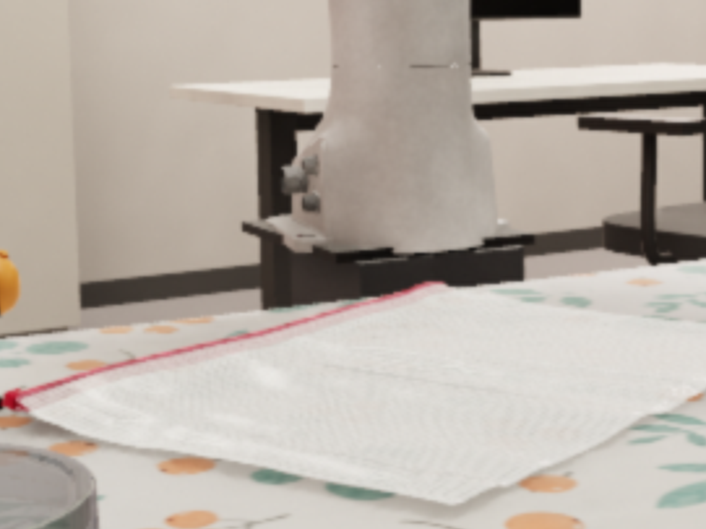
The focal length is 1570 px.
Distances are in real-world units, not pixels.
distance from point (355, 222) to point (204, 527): 630 mm.
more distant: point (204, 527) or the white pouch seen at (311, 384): The white pouch seen at (311, 384).
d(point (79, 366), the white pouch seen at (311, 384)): 150 mm.
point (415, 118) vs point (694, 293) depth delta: 186 mm.
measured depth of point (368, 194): 1195 mm.
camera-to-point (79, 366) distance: 852 mm.
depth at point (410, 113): 1185 mm.
